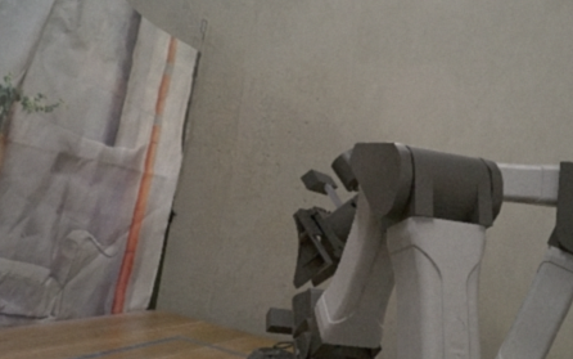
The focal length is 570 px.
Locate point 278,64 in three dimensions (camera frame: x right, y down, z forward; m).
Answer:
(-0.025, -0.339, 1.672)

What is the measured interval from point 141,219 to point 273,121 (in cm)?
46.8

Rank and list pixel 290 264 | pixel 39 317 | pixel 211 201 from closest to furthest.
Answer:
1. pixel 39 317
2. pixel 290 264
3. pixel 211 201

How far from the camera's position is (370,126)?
1512 millimetres

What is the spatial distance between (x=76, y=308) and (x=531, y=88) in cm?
123.5

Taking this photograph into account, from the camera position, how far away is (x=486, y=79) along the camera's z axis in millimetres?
1394

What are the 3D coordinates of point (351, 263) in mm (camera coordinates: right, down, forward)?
(64, 83, 570)

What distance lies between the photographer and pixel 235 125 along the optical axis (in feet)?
5.603

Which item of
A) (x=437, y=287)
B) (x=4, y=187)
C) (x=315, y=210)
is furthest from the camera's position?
(x=4, y=187)

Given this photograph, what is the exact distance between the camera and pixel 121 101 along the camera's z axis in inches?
58.92

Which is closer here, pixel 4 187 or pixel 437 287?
pixel 437 287

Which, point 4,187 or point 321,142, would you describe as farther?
point 321,142

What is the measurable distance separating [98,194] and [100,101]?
0.239 m

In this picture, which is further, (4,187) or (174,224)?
(174,224)

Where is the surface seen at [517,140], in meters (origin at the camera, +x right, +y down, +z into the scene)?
(0.541, -0.091, 1.341)

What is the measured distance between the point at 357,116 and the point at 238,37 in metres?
0.487

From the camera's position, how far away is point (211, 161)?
1728 mm

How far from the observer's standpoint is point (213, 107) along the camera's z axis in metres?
1.755

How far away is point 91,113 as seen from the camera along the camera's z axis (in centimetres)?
141.5

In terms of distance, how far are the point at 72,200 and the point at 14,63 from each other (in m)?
0.363

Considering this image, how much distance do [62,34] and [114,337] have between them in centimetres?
71.8

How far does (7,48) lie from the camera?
1.168 meters

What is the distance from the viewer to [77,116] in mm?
1379
